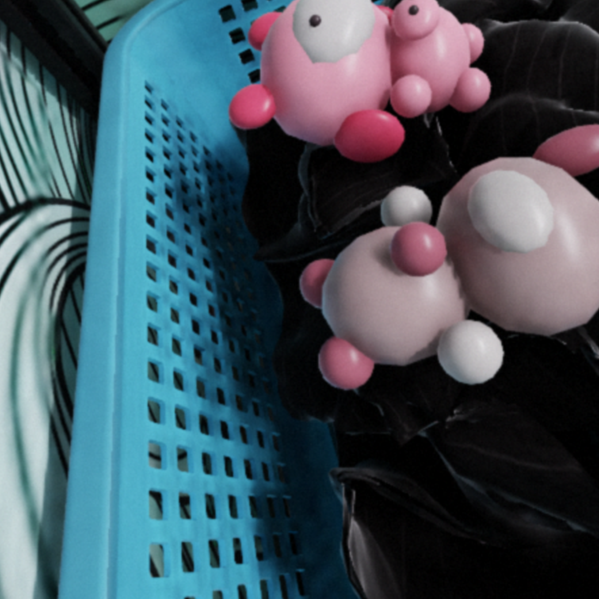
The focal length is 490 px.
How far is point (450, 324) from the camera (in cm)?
10.4
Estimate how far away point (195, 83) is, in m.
0.284
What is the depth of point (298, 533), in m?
0.187
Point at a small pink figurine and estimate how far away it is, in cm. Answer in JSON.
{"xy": [343, 71], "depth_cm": 13.8}
